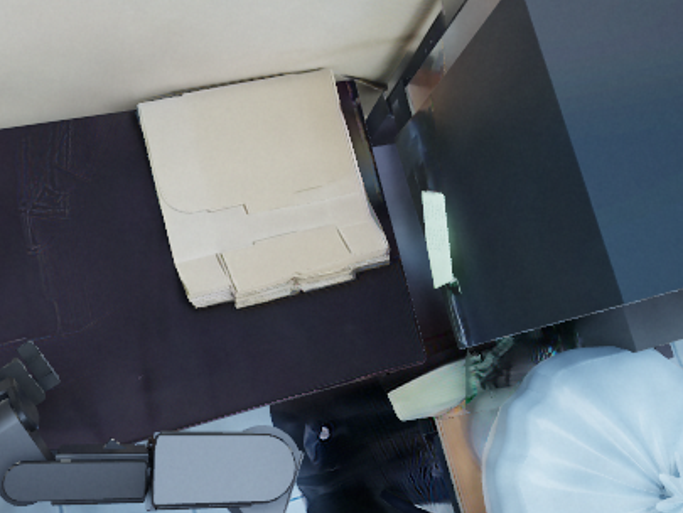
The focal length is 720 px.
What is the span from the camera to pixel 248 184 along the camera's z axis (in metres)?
1.232

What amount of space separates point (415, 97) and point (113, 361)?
0.670 meters

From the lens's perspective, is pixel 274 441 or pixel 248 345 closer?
pixel 274 441

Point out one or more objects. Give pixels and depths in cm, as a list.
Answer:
- pale sheet [422, 383]: 154.2 cm

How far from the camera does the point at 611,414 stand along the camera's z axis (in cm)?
126.1

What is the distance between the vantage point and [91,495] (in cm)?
82.1

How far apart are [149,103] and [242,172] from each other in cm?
19.3

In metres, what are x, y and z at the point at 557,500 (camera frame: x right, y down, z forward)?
(0.368, 0.415, 1.222)

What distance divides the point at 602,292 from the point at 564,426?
1.782ft

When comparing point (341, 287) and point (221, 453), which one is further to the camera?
point (341, 287)

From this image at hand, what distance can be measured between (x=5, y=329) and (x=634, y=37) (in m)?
0.985

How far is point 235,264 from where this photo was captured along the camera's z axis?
47.27 inches

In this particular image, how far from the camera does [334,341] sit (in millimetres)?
1238

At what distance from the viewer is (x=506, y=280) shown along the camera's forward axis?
100.3cm

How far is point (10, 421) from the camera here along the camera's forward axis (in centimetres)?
81.3

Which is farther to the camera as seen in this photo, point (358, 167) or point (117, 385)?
point (358, 167)

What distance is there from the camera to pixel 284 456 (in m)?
0.872

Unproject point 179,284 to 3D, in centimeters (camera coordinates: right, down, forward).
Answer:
(-26.7, 4.6, 120.5)
